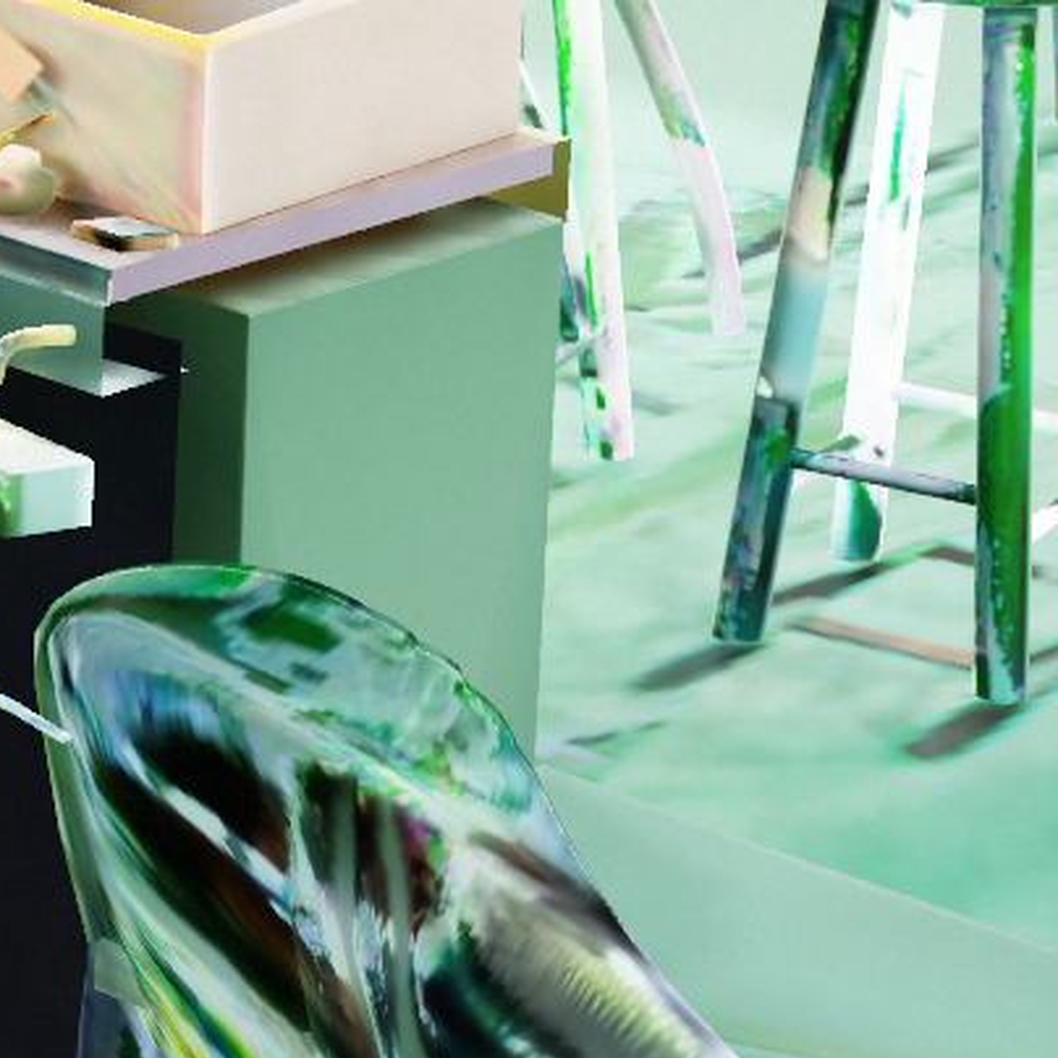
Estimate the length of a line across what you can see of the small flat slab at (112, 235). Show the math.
Physical size ≈ 3.7 cm
Edges: (78, 239), (167, 229)
Size in the image = √((167 - 78)² + (239 - 229)²) = 90 px
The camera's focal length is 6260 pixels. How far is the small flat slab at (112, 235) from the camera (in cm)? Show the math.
Distance from the camera = focal length · physical size / size in the image = 6260 · 3.7 / 90 = 257.4 cm
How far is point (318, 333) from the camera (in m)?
2.690
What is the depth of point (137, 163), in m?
2.640
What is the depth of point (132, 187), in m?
2.646
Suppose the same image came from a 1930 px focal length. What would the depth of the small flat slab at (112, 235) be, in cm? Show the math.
Distance from the camera = focal length · physical size / size in the image = 1930 · 3.7 / 90 = 79.3 cm
